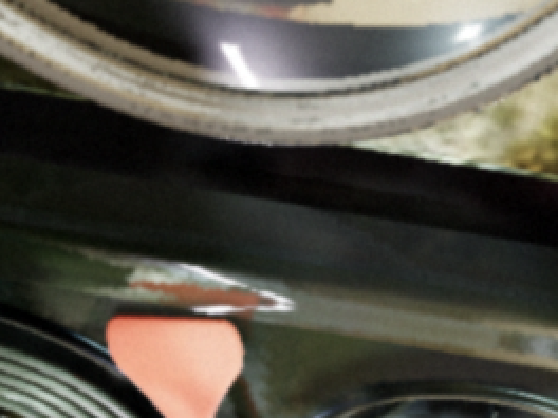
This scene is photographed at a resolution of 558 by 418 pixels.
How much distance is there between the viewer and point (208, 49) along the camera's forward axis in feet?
0.81

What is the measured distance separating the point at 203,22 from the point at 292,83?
3.9 cm

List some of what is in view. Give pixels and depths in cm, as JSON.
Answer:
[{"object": "red turner", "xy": [165, 359], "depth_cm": 27.4}]

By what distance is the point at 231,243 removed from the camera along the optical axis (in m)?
0.23

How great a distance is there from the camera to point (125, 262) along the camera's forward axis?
9.62 inches

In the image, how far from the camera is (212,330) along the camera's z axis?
263mm

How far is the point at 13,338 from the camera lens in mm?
362

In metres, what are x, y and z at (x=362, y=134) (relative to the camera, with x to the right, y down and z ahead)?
(0.033, -0.029, 0.246)

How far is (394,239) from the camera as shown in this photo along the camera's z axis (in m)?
0.24

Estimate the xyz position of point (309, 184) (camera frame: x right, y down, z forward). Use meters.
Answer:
(0.015, -0.011, 0.280)

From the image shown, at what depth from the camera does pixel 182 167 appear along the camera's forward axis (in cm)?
28.7

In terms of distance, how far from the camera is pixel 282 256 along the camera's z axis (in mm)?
229
